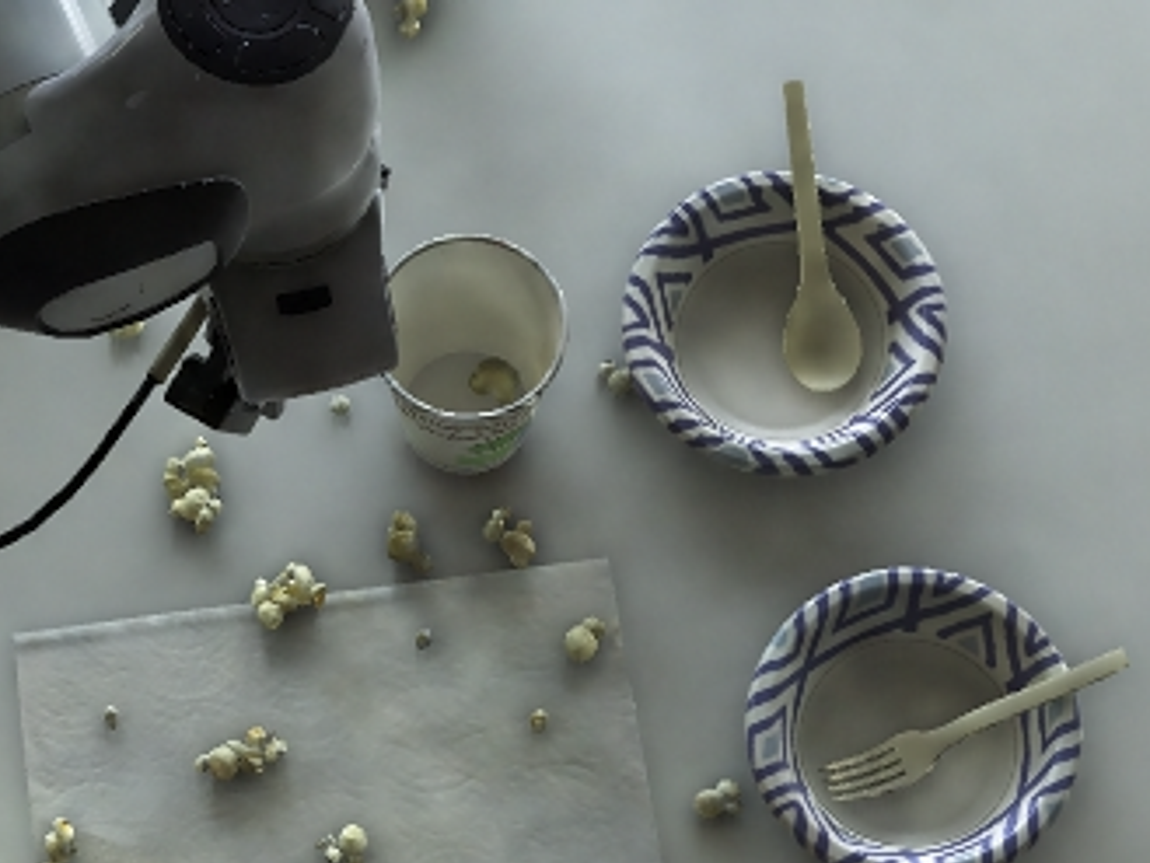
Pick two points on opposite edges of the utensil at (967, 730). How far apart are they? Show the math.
Physical size ≈ 14.8 cm
Opposite edges: (830, 793), (1128, 657)
Size in pixels = √((1128 - 830)² + (793 - 657)²) = 328 px
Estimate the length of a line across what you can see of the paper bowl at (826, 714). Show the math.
Physical size ≈ 15.1 cm
Opposite edges: (744, 730), (1079, 730)
Size in pixels = 1079 - 744 = 335 px
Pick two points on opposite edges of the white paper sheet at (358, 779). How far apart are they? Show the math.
Physical size ≈ 28.0 cm
Opposite edges: (31, 823), (639, 742)
Size in pixels = √((639 - 31)² + (823 - 742)²) = 613 px
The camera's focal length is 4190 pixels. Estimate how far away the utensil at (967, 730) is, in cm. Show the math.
Depth = focal length × physical size / size in pixels = 4190 × 14.8 / 328 = 189.1 cm
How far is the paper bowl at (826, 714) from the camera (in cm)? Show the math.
Depth = focal length × physical size / size in pixels = 4190 × 15.1 / 335 = 188.9 cm
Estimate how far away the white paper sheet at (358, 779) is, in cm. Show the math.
Depth = focal length × physical size / size in pixels = 4190 × 28.0 / 613 = 191.4 cm
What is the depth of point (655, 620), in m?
1.943
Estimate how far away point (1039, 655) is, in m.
1.903
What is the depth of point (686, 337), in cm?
198.0
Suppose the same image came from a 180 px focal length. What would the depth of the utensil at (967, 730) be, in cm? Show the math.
Depth = focal length × physical size / size in pixels = 180 × 14.8 / 328 = 8.1 cm
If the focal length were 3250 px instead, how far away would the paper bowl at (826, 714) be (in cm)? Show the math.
Depth = focal length × physical size / size in pixels = 3250 × 15.1 / 335 = 146.5 cm
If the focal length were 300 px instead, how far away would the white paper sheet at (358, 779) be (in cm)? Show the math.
Depth = focal length × physical size / size in pixels = 300 × 28.0 / 613 = 13.7 cm
